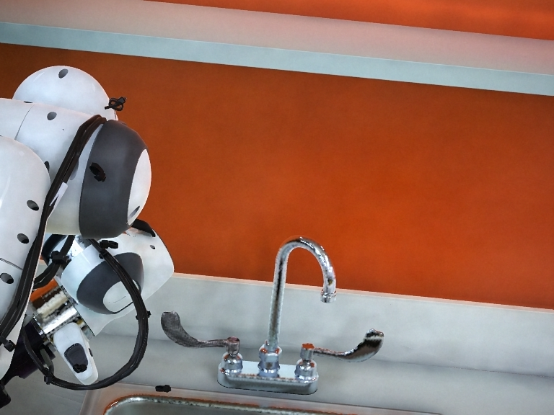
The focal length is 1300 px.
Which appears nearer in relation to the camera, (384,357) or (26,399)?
(26,399)

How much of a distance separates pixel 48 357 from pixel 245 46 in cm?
43.2

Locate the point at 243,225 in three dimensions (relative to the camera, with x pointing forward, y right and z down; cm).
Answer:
(182.2, -4.7, 2.6)

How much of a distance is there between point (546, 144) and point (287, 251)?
0.38 m

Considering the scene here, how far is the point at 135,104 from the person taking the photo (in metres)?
1.75

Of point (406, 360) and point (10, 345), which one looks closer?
point (10, 345)

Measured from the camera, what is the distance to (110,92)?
1749 millimetres

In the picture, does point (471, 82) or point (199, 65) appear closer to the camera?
point (471, 82)

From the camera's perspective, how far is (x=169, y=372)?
1808 millimetres

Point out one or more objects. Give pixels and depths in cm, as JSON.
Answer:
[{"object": "faucet spout", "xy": [277, 305], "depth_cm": 175.0}, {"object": "faucet handle", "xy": [376, 339], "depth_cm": 174.7}]

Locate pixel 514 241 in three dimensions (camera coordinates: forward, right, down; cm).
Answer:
(181.2, 33.1, 4.8)

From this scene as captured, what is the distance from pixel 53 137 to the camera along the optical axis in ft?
3.58

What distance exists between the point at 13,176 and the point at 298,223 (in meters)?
0.85

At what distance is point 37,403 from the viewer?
1.71m

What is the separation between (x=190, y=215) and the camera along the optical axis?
5.966 ft

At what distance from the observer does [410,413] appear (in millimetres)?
1762

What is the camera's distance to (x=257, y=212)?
1.81 metres

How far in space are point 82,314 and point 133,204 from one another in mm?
477
